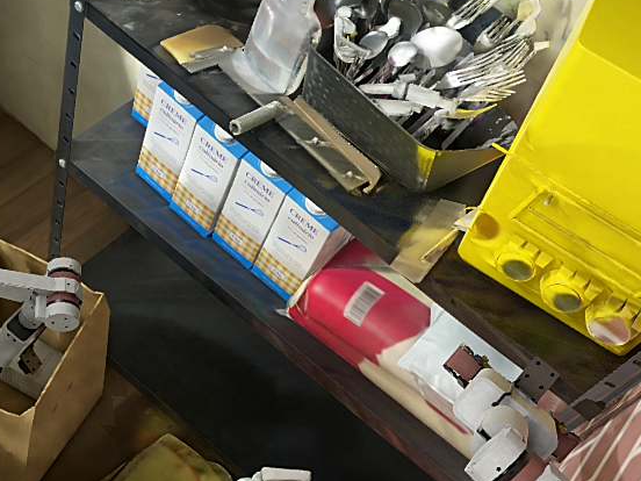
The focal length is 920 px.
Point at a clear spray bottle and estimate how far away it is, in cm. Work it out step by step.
Pixel: (286, 31)
Opposite edges: (261, 3), (320, 25)
Size in pixels = √((320 − 261)² + (25 − 3)²) = 63 px
True size ≈ 7.5 cm
Distance = focal length × true size / size in pixels = 920 × 7.5 / 63 = 109.5 cm
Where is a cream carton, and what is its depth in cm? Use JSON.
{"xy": [175, 131], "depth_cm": 126.8}
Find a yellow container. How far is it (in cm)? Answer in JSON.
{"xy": [623, 156], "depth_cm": 84.9}
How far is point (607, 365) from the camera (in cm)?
101.7
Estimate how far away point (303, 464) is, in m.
1.647
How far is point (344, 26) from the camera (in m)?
1.017
